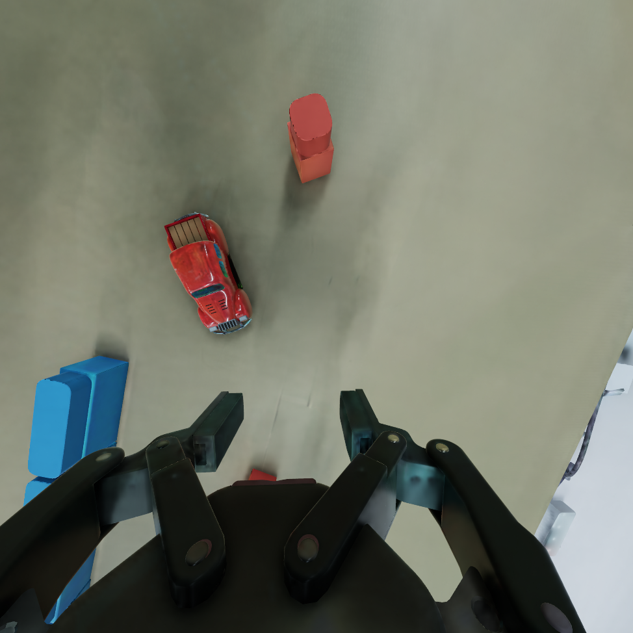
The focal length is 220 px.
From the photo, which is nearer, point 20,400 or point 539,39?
point 539,39

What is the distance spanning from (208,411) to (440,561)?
38.8cm

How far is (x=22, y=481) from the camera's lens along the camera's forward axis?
256 mm

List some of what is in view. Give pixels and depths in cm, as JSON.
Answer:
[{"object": "red block", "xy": [308, 142], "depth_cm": 17.1}, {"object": "red toy car", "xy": [196, 269], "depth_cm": 19.2}, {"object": "blue block", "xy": [80, 404], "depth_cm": 19.9}]

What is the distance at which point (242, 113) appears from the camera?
21.9 cm

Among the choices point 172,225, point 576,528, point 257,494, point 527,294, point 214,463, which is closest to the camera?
point 257,494

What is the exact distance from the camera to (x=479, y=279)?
24.2cm

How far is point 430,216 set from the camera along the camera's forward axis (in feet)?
0.766

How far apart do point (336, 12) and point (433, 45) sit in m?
0.097

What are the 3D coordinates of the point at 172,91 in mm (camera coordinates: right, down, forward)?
(-138, -215, 216)

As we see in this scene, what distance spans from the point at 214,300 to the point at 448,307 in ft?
0.814

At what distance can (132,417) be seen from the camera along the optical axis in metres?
0.251

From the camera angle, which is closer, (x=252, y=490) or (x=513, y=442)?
(x=252, y=490)

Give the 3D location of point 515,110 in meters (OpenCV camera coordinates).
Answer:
(0.204, -0.209, 0.224)

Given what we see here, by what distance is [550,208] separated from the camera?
0.235m

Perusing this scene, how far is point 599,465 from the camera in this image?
33.9cm

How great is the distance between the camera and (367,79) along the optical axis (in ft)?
0.715

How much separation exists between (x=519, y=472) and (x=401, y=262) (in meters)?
0.307
